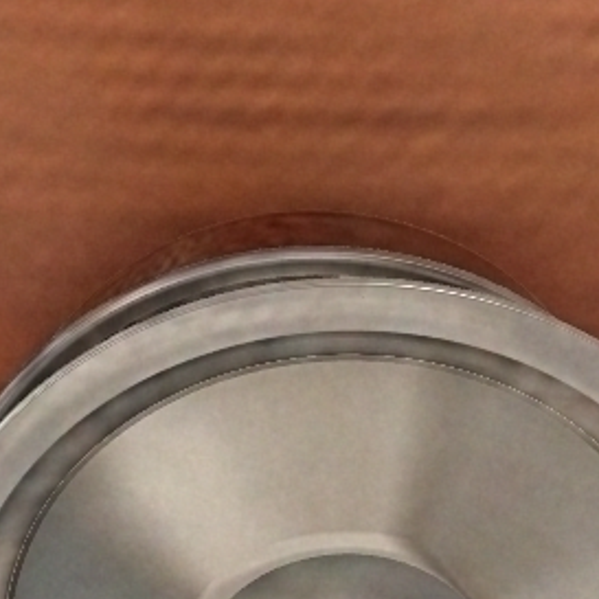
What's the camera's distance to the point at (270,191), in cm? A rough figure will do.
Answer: It's 19 centimeters away.
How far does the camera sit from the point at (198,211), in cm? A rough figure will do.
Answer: Somewhere near 19 centimeters.
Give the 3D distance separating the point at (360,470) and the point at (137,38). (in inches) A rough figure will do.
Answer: ~3 inches
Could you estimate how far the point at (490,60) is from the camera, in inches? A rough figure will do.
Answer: 7 inches or so.
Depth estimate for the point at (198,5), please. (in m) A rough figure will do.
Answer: It's 0.18 meters away.
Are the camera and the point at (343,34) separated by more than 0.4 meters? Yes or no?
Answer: No
